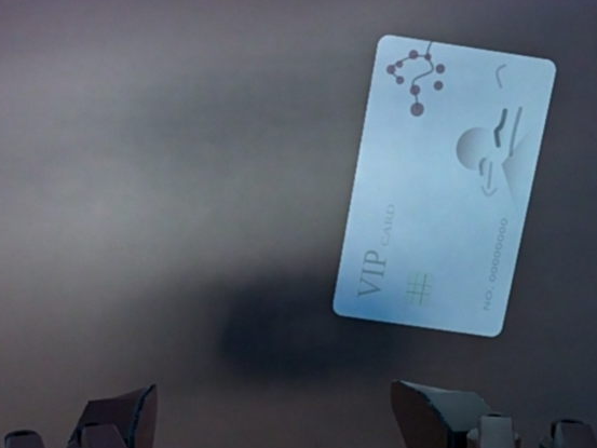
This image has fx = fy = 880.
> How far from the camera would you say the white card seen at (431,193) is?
Looks like 27.4 cm.
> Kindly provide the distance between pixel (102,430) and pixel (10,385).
About 13.4 cm.
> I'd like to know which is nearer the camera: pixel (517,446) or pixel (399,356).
The closer one is pixel (517,446).
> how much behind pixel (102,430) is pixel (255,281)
Around 12.3 cm, I think.
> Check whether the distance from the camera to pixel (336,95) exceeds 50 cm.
No.
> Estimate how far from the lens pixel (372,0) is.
26.8 cm from the camera.
